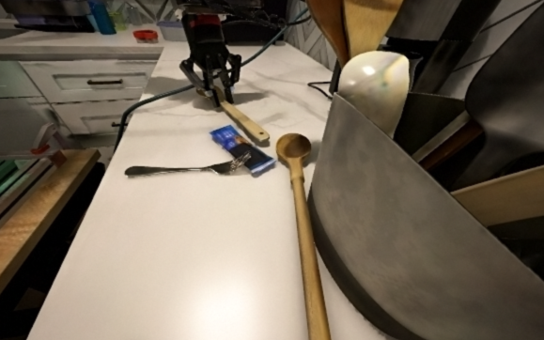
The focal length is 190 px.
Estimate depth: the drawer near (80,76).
80.6 centimeters.
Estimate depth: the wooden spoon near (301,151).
33.0 centimeters.
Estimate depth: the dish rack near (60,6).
79.5 centimeters.
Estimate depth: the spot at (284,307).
17.8 centimeters.
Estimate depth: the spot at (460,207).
8.1 centimeters.
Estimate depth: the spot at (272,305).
17.8 centimeters.
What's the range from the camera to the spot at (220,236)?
21.9 centimeters.
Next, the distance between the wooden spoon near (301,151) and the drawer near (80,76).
112.1 centimeters.
